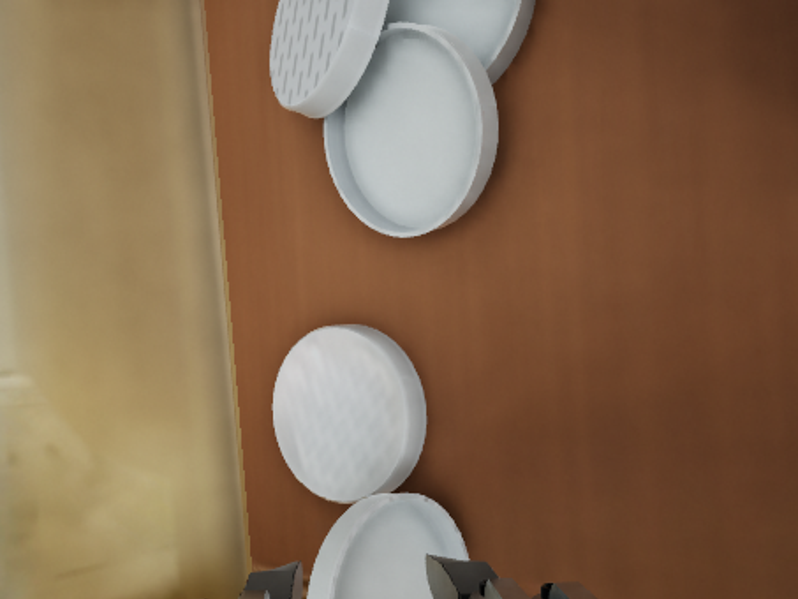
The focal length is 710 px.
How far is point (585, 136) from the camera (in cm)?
28.1
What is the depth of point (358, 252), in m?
0.356
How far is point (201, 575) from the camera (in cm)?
43.0
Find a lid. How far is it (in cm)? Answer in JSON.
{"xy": [376, 400], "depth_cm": 33.3}
